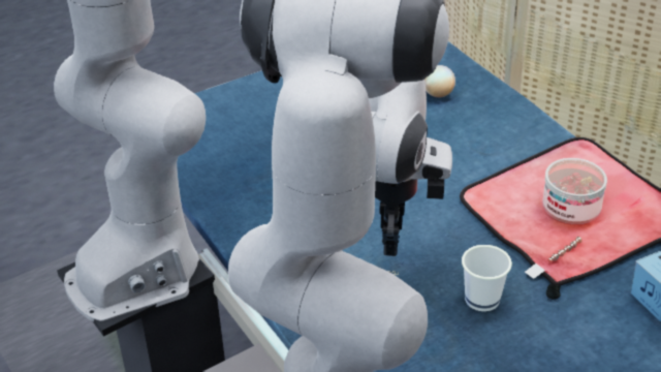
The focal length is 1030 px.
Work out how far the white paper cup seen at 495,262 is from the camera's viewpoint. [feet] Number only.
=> 5.5
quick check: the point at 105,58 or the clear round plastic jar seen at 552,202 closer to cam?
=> point at 105,58
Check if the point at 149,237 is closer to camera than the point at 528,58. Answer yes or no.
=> Yes
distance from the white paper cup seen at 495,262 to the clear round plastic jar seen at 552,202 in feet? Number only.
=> 0.7
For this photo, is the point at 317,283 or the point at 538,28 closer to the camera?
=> point at 317,283
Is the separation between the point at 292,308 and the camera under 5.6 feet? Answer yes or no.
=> Yes
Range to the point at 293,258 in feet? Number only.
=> 3.7
